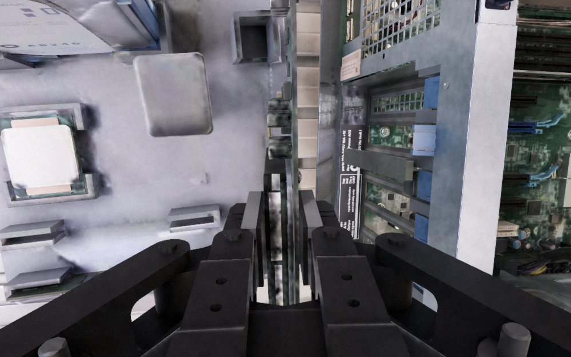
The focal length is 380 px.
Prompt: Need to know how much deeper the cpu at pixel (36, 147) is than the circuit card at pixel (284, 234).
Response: From the viewpoint, the cpu at pixel (36, 147) is farther than the circuit card at pixel (284, 234) by approximately 4.3 inches.

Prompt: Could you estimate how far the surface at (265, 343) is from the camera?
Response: The depth of the surface at (265, 343) is 2.9 inches.

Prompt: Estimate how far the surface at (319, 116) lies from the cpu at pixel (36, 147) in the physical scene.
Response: The 3D distance between the cpu at pixel (36, 147) and the surface at (319, 116) comes to 7.7 inches.

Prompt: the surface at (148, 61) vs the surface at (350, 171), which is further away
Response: Between the surface at (350, 171) and the surface at (148, 61), the one that lies farther from the camera is the surface at (350, 171).

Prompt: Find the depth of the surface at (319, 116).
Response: The surface at (319, 116) lies at roughly 11.1 inches from the camera.

